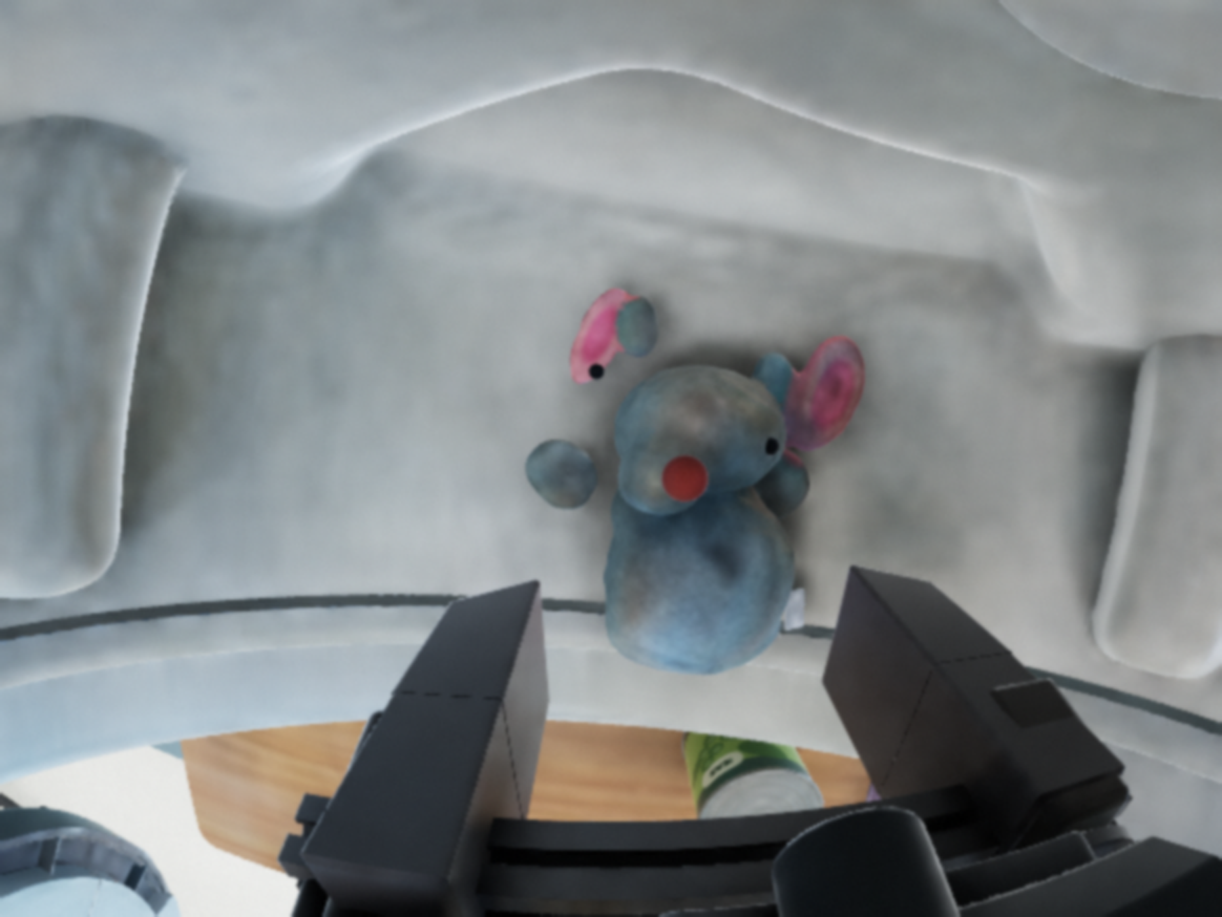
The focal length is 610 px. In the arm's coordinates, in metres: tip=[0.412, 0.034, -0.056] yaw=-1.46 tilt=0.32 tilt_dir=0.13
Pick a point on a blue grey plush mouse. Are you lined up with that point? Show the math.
Blue grey plush mouse: at (671, 610)
Spot straight below the gripper: (688, 613)
Gap right in the picture ≈ -0.003 m
Gap up in the picture ≈ 0.000 m
Picture right, in the arm's axes = (cos(yaw), sin(yaw)) = (cos(-1.46), sin(-1.46)) = (0.111, -0.994)
Picture up, in the arm's axes = (-sin(yaw), cos(yaw)) = (0.994, 0.111)
Move = gap right * picture right + gap up * picture up = -0.003 * (0.111, -0.994) + 0.000 * (0.994, 0.111) = (0.000, 0.003) m
Target = tip + move = (0.412, 0.034) + (0.000, 0.003) = (0.412, 0.037) m
Distance to move = sqrt(0.000^2 + 0.003^2) = 0.003 m
Lined up (within 0.02 m)? 0.003 < 0.02, so yes
